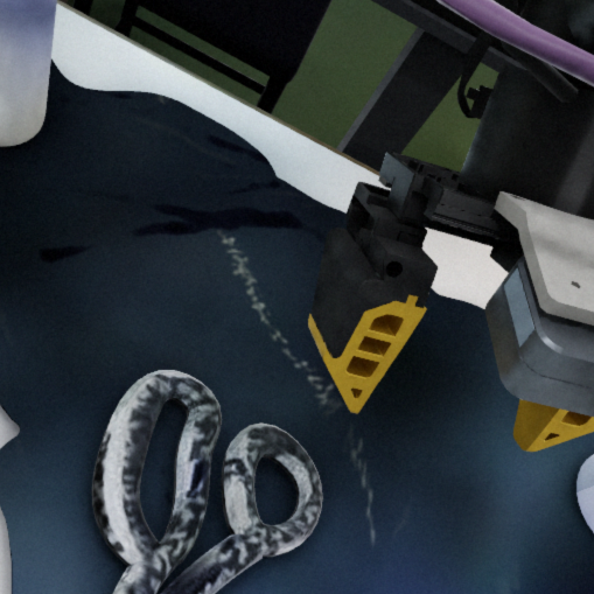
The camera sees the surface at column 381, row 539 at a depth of 17.5 inches.
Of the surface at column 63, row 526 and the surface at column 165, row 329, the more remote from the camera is the surface at column 165, row 329.
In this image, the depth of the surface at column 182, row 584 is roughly 15.1 inches.
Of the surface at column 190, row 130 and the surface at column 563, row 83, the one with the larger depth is the surface at column 190, row 130.
